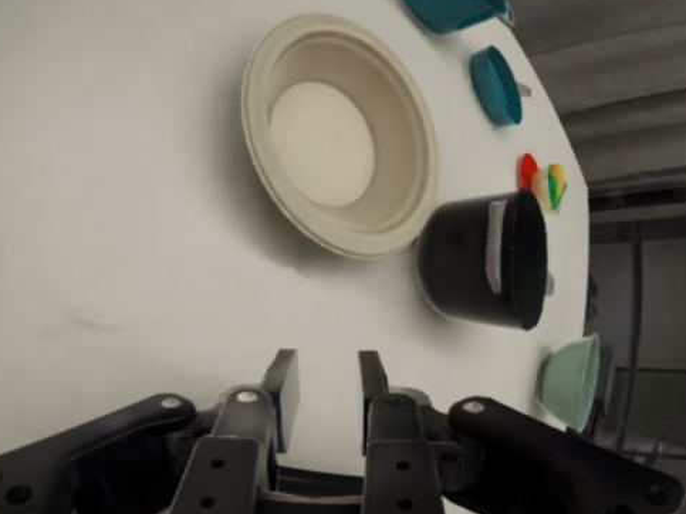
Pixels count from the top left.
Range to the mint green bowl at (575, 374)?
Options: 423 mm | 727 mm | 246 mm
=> 423 mm
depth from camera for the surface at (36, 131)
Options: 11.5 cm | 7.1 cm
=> 11.5 cm
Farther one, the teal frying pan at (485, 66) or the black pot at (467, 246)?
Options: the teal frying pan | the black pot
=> the teal frying pan
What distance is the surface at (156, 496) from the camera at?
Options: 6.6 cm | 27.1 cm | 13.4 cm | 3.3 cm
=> 6.6 cm
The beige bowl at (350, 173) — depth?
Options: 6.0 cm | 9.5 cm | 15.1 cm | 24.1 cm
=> 24.1 cm
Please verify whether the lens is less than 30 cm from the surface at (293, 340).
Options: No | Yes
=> Yes
